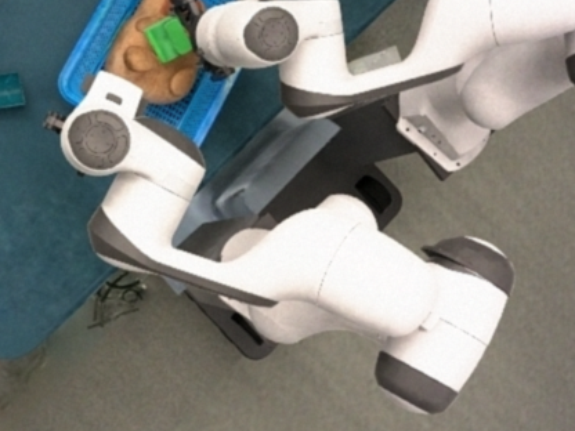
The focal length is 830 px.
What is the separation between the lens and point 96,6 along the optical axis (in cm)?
153.2

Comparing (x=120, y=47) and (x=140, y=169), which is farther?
(x=120, y=47)

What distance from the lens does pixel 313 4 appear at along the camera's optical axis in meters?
1.109

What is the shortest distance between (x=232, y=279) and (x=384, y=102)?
2.782ft

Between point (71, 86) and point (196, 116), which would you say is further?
point (196, 116)

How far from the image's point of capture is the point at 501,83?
132.9 cm

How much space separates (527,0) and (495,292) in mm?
348

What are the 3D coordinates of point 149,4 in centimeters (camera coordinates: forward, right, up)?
(147.9, -24.5, 37.5)

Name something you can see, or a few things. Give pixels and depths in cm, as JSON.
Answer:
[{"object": "green block", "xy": [166, 39], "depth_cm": 143.1}]

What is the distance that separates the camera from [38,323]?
1475 mm

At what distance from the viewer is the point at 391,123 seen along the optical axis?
175.6 centimetres

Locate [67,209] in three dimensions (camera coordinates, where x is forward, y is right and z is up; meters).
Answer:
(1.500, -0.401, 0.011)

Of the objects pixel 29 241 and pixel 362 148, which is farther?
pixel 362 148

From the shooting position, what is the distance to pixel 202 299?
1.988m

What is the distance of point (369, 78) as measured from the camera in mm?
1122

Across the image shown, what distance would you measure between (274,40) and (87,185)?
1.951 ft

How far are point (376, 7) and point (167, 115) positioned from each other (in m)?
0.494

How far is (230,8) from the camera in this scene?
1113 mm
